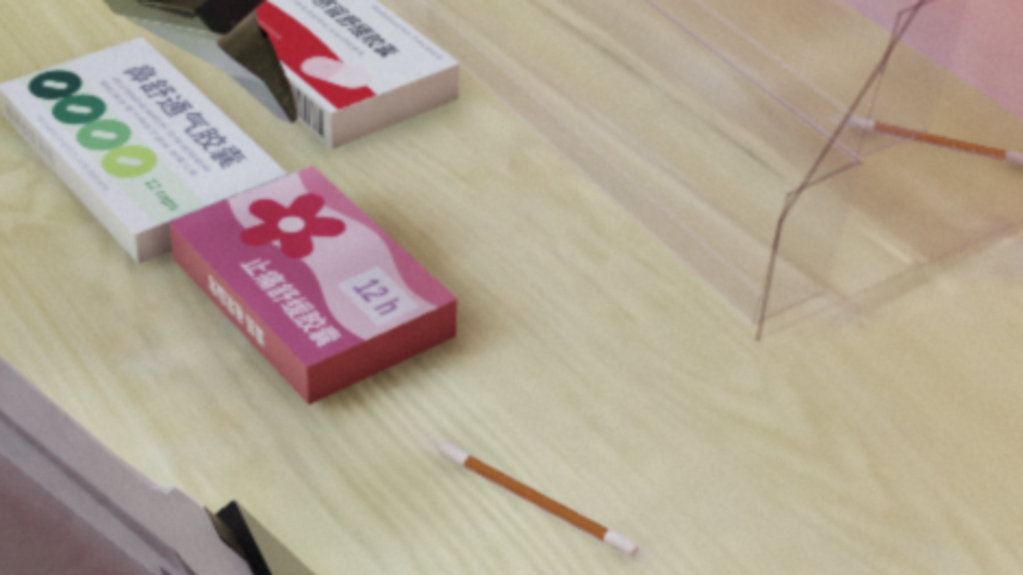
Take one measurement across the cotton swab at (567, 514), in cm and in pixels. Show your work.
True size ≈ 9.7 cm
Edges: (423, 438), (651, 559)
Apparent size = √((651 − 423)² + (559 − 438)²) = 258 px
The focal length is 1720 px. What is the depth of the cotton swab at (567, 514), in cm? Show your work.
Distance from the camera = focal length × true size ÷ apparent size = 1720 × 9.7 ÷ 258 = 64.7 cm
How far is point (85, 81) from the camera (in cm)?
76.7
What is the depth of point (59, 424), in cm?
30.1
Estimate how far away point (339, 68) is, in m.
0.78
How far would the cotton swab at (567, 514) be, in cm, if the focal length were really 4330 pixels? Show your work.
Distance from the camera = focal length × true size ÷ apparent size = 4330 × 9.7 ÷ 258 = 162.8 cm
